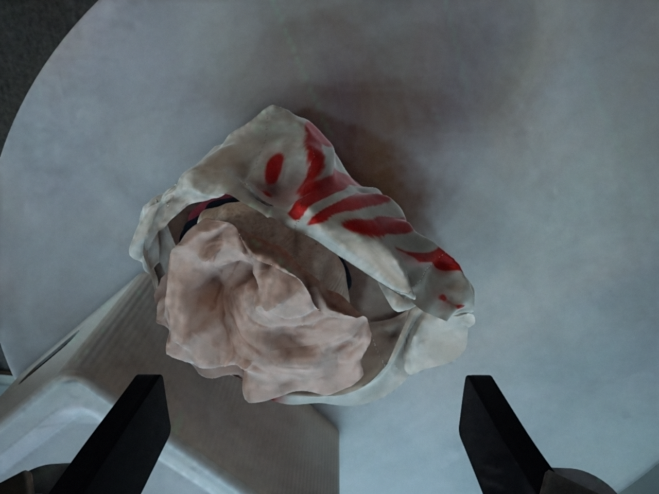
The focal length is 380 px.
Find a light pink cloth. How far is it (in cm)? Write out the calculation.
Pixel: (214, 310)
Edge pixels: (168, 269), (360, 378)
Apparent size = sqrt((360 - 168)**2 + (378 - 269)**2) = 221 px
Real size ~ 19.0 cm
Depth = focal length * real size / apparent size = 380 * 19.0 / 221 = 32.7 cm
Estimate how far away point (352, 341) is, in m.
0.321
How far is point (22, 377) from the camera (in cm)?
45.5
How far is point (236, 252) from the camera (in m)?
0.293
